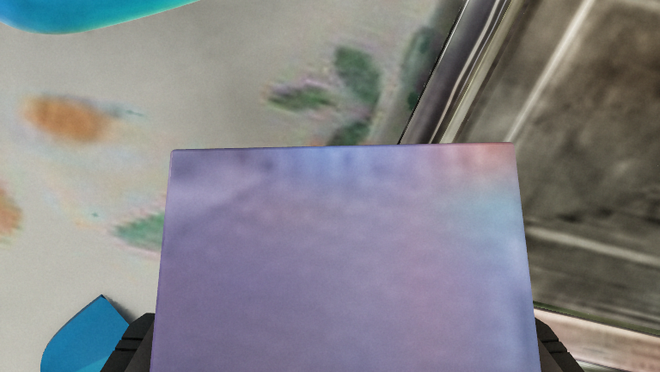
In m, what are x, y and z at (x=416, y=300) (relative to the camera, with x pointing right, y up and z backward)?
(0.016, -0.021, -0.141)

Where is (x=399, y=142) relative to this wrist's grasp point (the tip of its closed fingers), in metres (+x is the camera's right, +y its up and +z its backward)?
(0.019, 0.045, -0.057)

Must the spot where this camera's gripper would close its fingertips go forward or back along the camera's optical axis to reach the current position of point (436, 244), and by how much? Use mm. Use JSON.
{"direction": "back", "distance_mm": 32}

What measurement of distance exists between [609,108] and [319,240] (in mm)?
136

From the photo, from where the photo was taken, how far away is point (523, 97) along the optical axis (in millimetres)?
240

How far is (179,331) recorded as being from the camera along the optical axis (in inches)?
5.48

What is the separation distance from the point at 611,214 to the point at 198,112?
145 millimetres

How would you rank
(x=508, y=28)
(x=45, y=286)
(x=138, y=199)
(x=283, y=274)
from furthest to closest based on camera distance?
(x=45, y=286)
(x=138, y=199)
(x=508, y=28)
(x=283, y=274)

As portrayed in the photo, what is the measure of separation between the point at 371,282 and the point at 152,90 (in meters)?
0.13

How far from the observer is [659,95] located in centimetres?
24.0

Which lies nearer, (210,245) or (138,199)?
(210,245)

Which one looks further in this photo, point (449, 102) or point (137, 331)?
point (449, 102)

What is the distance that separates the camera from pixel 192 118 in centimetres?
24.8

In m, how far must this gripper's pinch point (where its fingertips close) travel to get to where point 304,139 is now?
0.09

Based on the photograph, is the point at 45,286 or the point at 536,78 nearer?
the point at 536,78

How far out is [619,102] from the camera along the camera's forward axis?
0.793 ft

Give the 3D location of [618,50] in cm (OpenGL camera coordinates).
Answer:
(8.5, 4.0, -23.0)

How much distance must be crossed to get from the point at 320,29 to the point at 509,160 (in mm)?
95

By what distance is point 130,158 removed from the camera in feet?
0.84

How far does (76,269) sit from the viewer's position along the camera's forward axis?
29.0 cm

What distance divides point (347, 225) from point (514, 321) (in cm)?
3.5

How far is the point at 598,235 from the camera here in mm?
277

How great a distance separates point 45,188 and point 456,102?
142 millimetres

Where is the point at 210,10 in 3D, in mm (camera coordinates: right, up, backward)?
(-35, 50, -224)

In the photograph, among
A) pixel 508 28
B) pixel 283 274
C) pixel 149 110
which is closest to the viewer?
pixel 283 274

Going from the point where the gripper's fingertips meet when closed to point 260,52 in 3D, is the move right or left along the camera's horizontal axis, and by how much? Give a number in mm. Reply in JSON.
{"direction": "left", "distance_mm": 23}

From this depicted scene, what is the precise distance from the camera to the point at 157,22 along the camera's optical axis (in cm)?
22.6
